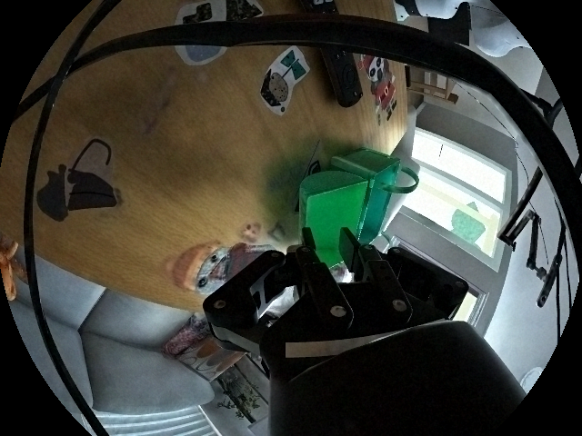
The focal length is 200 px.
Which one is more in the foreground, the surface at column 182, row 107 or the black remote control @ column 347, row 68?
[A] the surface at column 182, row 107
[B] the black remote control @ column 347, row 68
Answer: [A]
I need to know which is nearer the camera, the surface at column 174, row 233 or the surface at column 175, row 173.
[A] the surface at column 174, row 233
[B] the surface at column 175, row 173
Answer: [B]
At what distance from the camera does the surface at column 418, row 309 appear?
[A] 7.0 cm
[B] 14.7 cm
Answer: [A]
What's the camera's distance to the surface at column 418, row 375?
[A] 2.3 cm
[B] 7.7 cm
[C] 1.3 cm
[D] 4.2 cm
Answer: [A]
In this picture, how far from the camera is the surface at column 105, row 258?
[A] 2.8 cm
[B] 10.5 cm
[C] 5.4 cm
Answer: [B]
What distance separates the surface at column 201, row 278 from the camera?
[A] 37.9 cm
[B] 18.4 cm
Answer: [B]
